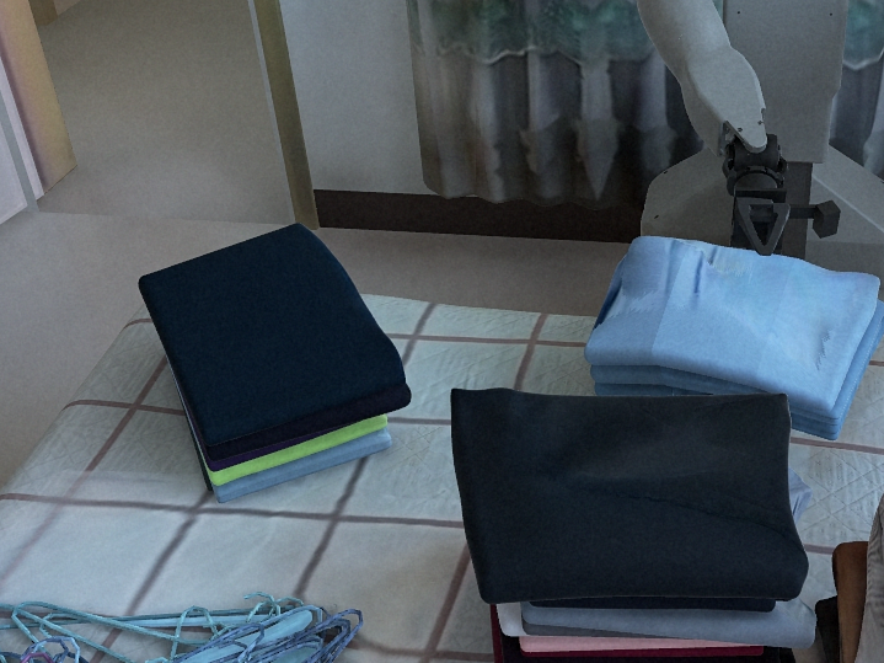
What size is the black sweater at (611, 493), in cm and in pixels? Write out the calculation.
Real span: about 29.8 cm
Endpoints: (459, 496), (789, 490)
Apparent span = sqrt((789 - 459)^2 + (496 - 490)^2) = 330 px
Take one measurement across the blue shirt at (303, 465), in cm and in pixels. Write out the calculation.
Real span: about 21.4 cm
Endpoints: (214, 493), (390, 438)
Apparent span = sqrt((390 - 214)^2 + (493 - 438)^2) = 184 px
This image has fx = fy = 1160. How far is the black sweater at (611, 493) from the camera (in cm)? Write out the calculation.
Distance from the camera = focal length * real span / apparent span = 1160 * 29.8 / 330 = 104.8 cm
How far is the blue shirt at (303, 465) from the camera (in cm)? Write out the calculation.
Distance from the camera = focal length * real span / apparent span = 1160 * 21.4 / 184 = 134.9 cm
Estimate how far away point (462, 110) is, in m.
2.546
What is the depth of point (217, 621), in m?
1.192
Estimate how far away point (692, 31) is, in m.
1.641
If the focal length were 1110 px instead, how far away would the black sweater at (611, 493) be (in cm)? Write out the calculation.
Distance from the camera = focal length * real span / apparent span = 1110 * 29.8 / 330 = 100.2 cm
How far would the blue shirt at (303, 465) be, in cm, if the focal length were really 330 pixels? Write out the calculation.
Distance from the camera = focal length * real span / apparent span = 330 * 21.4 / 184 = 38.4 cm
